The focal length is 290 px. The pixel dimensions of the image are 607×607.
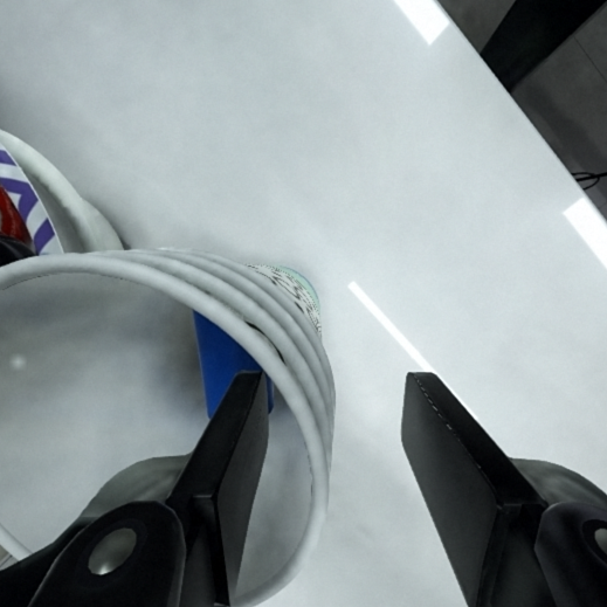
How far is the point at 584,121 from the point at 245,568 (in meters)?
1.286

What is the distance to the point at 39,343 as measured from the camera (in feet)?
0.256

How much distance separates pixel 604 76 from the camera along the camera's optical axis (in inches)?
31.80

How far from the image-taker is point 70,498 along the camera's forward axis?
83 millimetres

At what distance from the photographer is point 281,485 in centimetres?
8.4

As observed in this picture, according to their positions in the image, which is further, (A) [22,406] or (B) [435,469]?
(A) [22,406]

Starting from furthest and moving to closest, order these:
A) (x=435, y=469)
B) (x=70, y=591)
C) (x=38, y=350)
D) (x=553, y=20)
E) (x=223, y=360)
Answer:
(x=553, y=20), (x=223, y=360), (x=38, y=350), (x=435, y=469), (x=70, y=591)

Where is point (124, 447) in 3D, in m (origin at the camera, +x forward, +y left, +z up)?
(0.101, 0.062, -0.051)

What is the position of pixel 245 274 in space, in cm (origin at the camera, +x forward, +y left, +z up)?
(7.6, 1.5, 0.7)

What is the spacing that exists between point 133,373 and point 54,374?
0.030 m

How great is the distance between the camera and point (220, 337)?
0.348 ft

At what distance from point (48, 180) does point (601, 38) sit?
1.328 metres

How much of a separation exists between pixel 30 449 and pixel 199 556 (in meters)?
0.077

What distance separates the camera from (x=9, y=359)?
73 millimetres

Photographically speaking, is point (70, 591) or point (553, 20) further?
point (553, 20)

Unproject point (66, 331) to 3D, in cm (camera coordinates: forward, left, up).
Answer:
(8.3, 6.7, -0.9)

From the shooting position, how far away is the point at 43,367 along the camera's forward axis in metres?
0.082

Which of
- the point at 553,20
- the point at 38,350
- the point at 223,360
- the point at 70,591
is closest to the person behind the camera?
the point at 70,591

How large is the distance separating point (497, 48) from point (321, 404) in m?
0.790

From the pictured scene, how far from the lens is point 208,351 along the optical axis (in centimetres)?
11.0

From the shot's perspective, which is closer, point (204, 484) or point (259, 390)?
point (204, 484)

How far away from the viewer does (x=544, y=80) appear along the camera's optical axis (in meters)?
0.832

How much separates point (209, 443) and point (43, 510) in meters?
0.071
